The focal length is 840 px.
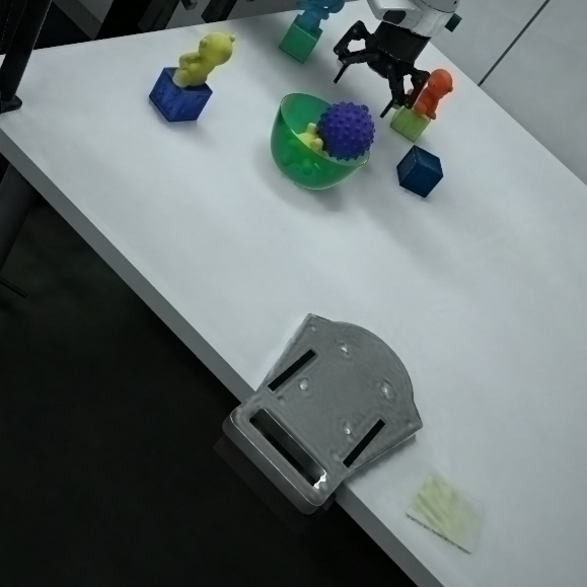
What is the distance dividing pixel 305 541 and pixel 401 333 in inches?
25.59

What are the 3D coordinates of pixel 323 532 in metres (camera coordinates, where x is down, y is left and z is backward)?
(0.462, -0.060, -1.647)

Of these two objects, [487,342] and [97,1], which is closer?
[487,342]

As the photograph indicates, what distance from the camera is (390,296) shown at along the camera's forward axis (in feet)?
3.83

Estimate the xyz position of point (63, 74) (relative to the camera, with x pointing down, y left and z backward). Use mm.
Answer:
(-288, 302, -1106)

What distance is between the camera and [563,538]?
1.03 meters

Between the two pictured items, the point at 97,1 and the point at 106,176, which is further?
the point at 97,1

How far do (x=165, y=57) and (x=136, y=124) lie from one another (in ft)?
0.65

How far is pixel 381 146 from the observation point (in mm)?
1448

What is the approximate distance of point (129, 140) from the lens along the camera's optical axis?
108.8 centimetres

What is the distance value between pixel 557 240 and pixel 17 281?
3.415 ft

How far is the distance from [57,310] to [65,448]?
0.30m

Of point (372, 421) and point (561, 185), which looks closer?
point (372, 421)

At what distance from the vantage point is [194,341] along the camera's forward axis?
93.9cm

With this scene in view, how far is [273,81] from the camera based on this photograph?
1395 mm

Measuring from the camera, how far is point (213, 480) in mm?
1593

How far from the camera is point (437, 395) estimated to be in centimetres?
107.8
